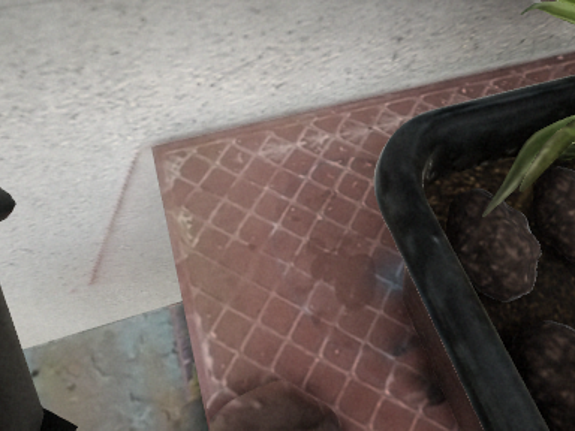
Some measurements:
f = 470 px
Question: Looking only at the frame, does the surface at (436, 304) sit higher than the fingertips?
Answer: No.

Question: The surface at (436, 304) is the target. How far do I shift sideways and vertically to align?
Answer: 5.0 centimeters to the right / 5.3 centimeters down.

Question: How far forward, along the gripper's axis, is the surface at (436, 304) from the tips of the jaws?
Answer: 4.9 centimeters.

